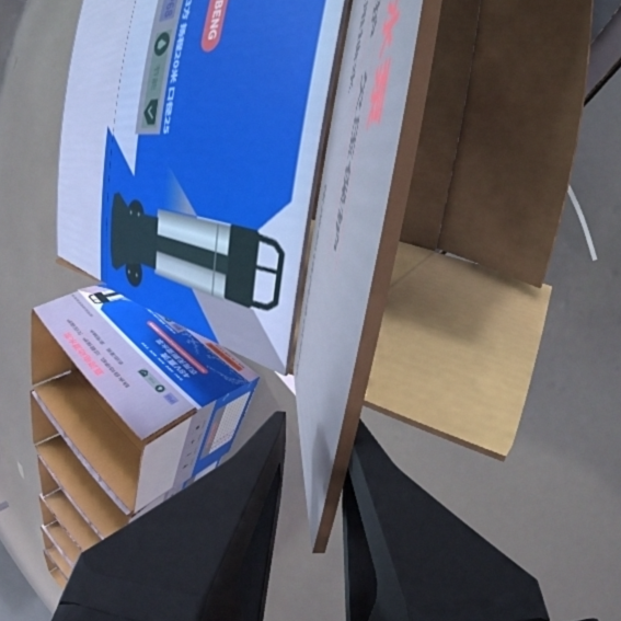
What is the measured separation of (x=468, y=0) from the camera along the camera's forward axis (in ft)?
0.96

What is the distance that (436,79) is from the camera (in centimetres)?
33.2

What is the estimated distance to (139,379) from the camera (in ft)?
2.15

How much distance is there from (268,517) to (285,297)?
117mm

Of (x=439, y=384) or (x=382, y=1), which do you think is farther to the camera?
(x=439, y=384)

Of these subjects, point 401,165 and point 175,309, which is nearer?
point 401,165

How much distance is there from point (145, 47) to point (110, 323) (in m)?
0.62

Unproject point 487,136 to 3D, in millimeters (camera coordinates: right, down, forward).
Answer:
(150, -152, 312)

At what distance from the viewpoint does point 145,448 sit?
0.56 metres

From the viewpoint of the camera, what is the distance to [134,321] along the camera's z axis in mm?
778

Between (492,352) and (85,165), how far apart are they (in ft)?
1.05

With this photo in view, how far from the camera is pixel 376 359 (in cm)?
21.6

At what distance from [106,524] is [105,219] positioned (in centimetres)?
84.2

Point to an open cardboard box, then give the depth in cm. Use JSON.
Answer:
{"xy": [83, 533], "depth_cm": 94.1}

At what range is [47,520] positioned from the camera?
1.08m

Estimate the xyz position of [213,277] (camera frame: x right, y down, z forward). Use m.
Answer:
(-0.053, -0.018, 0.221)

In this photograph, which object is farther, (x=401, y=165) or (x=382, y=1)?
(x=382, y=1)

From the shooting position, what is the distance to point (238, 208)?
0.20 m
